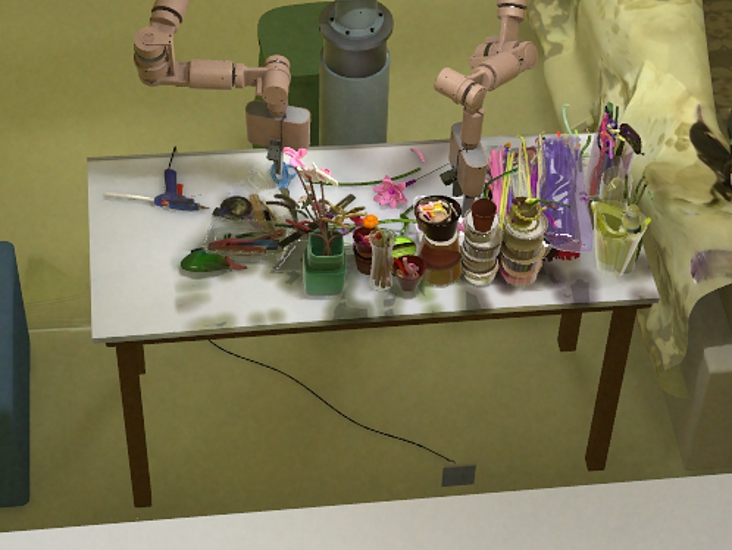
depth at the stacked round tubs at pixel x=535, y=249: 4.3 meters
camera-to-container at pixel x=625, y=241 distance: 4.3 meters
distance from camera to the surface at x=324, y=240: 4.3 meters
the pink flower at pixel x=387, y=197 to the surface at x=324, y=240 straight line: 0.3 meters
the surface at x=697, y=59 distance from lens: 5.0 meters
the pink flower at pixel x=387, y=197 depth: 4.6 meters
